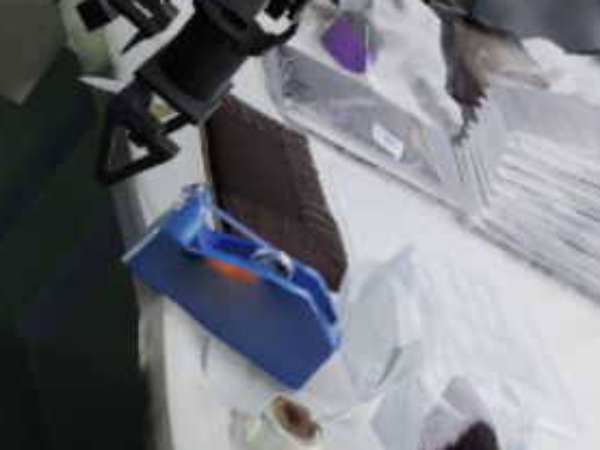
Quick sanity check: the crumpled plastic wrap at (399, 61) more than 1.2 meters out from the camera? Answer: Yes.
Could you figure out which of point (453, 87) and the translucent plastic sheet at (384, 347) is farther away? Answer: Point (453, 87).
What's the distance from my viewpoint to point (462, 102)? Answer: About 2.56 meters.
What is the distance between the camera and the blue tape dispenser at (222, 290)? Answer: About 1.73 meters.
